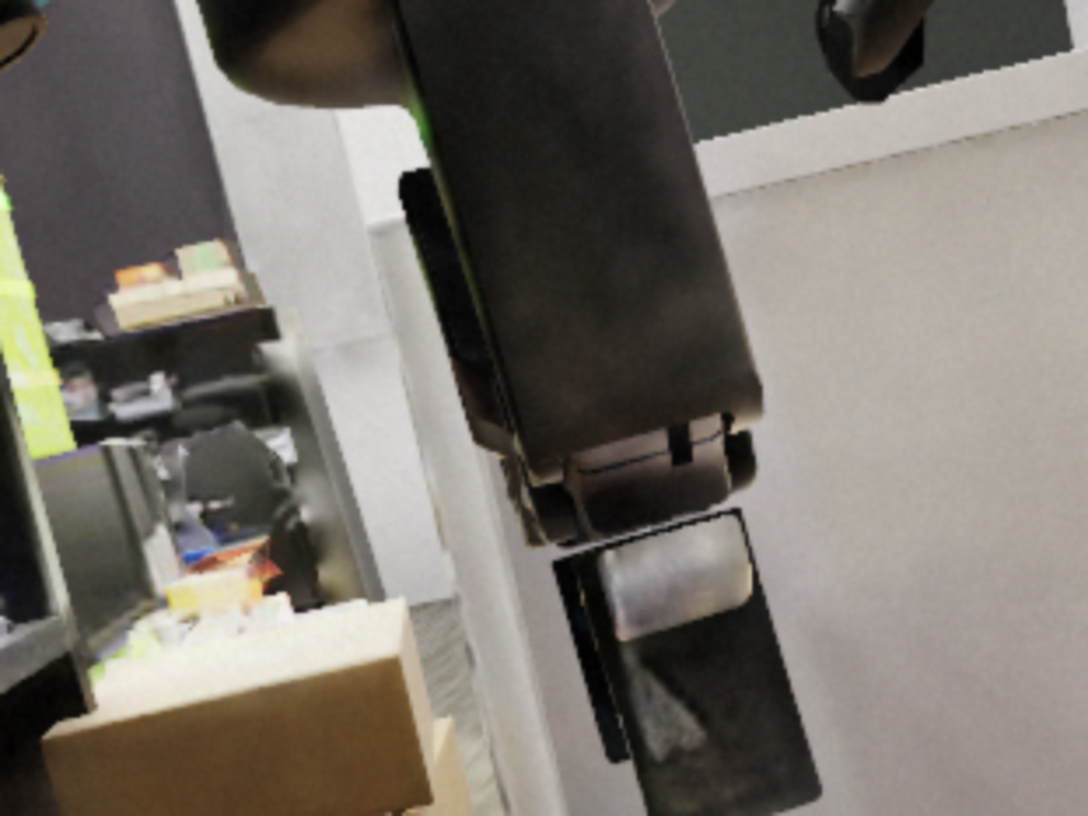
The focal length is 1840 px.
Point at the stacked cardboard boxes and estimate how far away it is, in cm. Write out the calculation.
Location: (295, 751)
Endpoints: (53, 788), (426, 696)
Size in pixels = √((426 − 53)² + (788 − 696)²) = 384 px
Actual size ≈ 26.2 cm
Distance from the camera = focal length × actual size ÷ size in pixels = 1840 × 26.2 ÷ 384 = 125.5 cm
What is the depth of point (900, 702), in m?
1.627
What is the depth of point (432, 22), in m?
0.196
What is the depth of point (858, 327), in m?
1.568
